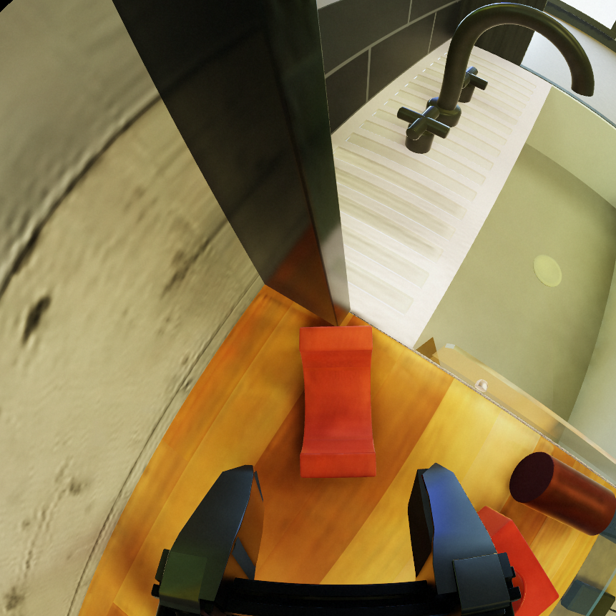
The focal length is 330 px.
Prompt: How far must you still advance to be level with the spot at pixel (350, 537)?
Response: 8 millimetres

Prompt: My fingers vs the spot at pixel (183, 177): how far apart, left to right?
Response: left: 43 millimetres

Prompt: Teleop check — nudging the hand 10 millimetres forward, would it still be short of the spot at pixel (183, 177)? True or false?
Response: true

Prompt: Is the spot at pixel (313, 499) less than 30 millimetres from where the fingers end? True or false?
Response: false

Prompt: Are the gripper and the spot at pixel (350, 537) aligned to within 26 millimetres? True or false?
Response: false

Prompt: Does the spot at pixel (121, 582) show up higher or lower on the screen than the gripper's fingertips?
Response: lower

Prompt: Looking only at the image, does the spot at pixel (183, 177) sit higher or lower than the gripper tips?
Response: higher

